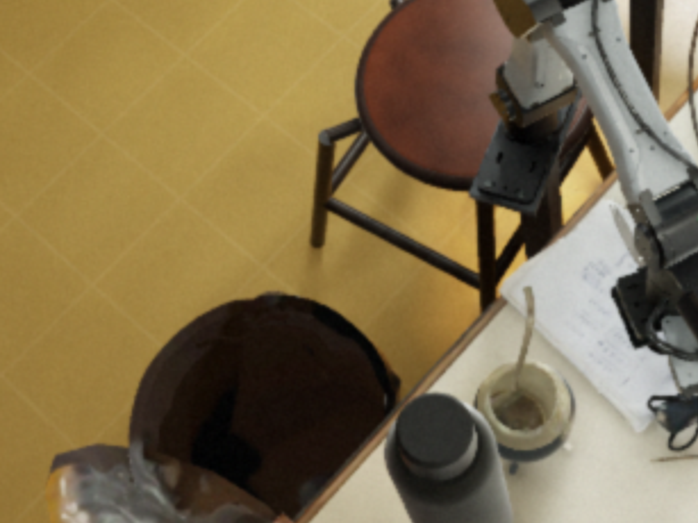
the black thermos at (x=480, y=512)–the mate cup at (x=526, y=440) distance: 0.12 metres
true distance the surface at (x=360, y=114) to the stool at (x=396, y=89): 0.06 metres
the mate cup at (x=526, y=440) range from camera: 1.44 metres
